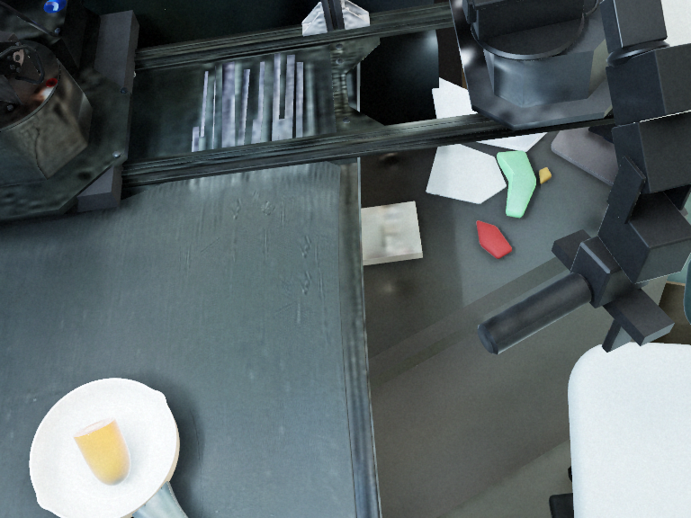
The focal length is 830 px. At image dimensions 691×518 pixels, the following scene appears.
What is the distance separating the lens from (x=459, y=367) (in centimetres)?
96.2

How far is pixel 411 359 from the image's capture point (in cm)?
90.4

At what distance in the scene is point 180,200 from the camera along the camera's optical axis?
825mm

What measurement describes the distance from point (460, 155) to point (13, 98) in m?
0.510

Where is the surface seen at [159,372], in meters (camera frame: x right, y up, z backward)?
(-0.161, -0.098, -0.717)

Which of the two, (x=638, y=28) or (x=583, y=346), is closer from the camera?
(x=638, y=28)

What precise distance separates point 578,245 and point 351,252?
0.728 feet

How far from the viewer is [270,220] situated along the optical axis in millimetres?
794

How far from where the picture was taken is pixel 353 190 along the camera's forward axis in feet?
2.633

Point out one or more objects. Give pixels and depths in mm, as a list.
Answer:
- green toy (519, 160): 971 mm
- small red toy (487, 239): 925 mm
- yellow-orange toy (98, 437): 638 mm

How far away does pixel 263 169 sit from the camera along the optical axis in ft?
2.731

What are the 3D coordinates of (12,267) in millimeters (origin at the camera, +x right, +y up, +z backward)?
(-324, -8, -807)

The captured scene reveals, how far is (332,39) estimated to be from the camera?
0.921 metres

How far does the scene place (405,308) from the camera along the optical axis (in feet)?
2.969

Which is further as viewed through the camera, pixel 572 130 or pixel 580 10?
pixel 572 130

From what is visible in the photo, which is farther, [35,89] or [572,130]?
[572,130]

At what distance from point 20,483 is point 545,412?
78.9 cm

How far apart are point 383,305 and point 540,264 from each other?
17.8cm
